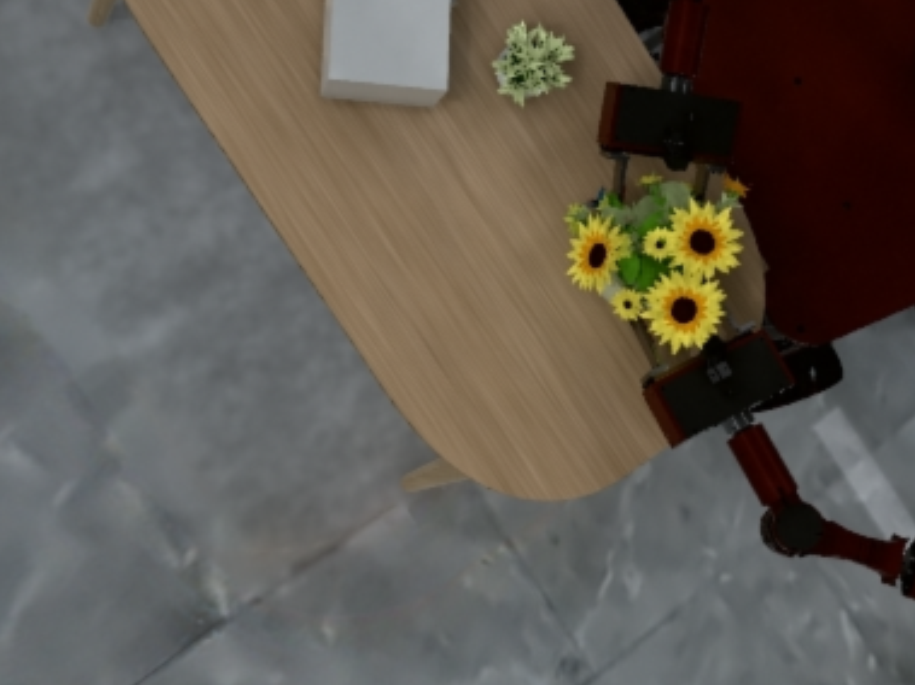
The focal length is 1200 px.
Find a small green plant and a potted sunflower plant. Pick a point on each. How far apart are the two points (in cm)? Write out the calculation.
Small green plant: at (522, 80), depth ≈ 144.0 cm
Potted sunflower plant: at (665, 273), depth ≈ 138.9 cm
Gap in the image plane ≈ 28.3 cm
Depth gap = 144.0 - 138.9 = 5.1 cm
Total distance = sqrt(gap in the image plane^2 + depth gap^2) = sqrt(28.3^2 + 5.1^2) = 28.8 cm
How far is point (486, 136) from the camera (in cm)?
146.5
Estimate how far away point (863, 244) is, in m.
1.746
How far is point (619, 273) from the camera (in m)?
1.406
